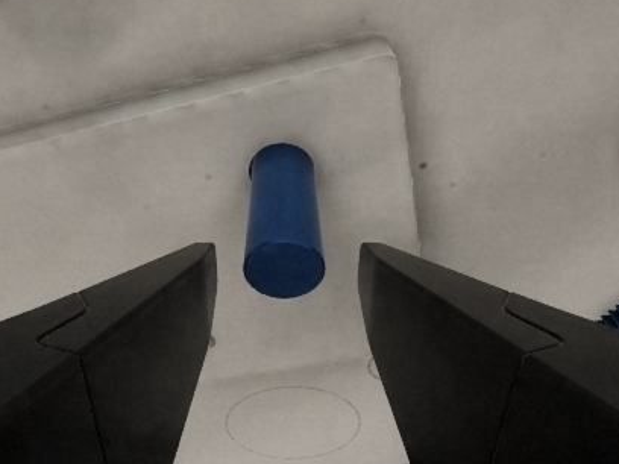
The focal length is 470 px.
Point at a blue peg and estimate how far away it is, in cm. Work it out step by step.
Pixel: (289, 170)
Edges: (247, 220), (319, 220)
Apparent size = 319 − 247 = 72 px
Real size ≈ 1.5 cm
Depth = focal length × real size / apparent size = 470 × 1.5 / 72 = 9.8 cm
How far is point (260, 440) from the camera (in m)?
0.225
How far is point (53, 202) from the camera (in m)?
0.126
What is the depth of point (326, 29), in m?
0.113
